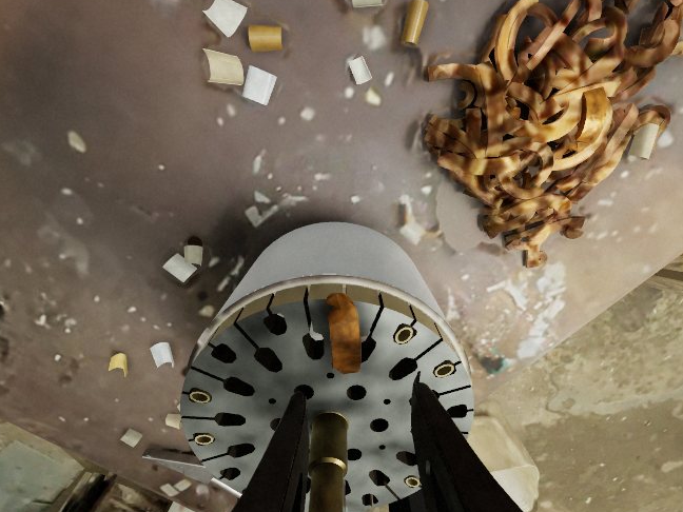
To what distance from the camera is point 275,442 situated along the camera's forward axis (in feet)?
0.243

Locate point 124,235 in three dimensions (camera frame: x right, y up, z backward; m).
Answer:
(-0.140, 0.013, -0.204)

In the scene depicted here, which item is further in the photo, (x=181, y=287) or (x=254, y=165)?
(x=181, y=287)

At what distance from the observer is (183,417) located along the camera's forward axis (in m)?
0.131

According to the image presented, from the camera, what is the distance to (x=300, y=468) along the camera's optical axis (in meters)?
0.078

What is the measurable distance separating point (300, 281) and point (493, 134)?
0.423 ft

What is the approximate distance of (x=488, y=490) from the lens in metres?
0.058

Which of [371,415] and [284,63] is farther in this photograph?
[284,63]

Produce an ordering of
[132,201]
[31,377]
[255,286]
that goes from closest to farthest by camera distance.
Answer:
1. [255,286]
2. [132,201]
3. [31,377]

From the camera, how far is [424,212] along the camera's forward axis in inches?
7.76

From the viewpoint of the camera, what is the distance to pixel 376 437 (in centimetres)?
13.5

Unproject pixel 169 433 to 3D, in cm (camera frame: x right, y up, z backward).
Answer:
(-14.6, -15.1, -26.7)

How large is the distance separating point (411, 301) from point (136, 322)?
20.8cm

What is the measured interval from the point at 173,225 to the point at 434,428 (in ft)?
0.633

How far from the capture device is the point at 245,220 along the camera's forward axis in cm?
20.0

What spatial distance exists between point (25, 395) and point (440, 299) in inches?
13.07

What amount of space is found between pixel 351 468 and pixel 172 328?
6.36 inches

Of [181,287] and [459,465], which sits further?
[181,287]

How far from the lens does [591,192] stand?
0.191 metres

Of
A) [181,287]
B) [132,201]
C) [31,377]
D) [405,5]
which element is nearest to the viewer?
[405,5]

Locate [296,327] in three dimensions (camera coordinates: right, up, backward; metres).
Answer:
(-0.016, -0.026, -0.114)

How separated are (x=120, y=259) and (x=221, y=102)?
125mm

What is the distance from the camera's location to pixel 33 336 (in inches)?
9.13
